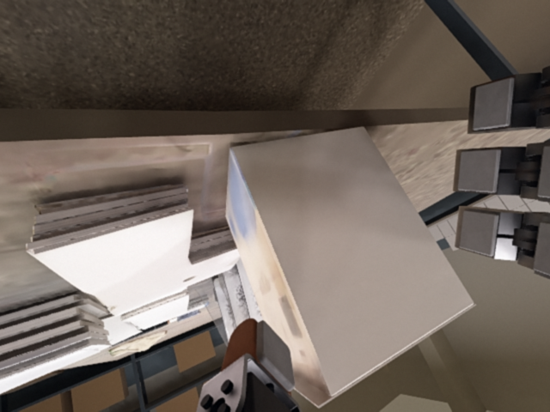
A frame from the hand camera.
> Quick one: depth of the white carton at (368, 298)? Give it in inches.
5.7 inches
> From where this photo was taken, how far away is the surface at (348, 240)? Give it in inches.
6.3 inches
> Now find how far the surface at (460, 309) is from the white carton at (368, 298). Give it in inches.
2.5 inches
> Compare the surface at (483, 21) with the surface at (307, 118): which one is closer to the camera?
the surface at (307, 118)
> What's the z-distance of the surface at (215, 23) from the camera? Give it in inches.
31.8 inches
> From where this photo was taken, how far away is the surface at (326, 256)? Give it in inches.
6.0 inches
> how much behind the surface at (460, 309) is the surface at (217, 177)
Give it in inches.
1.8 inches
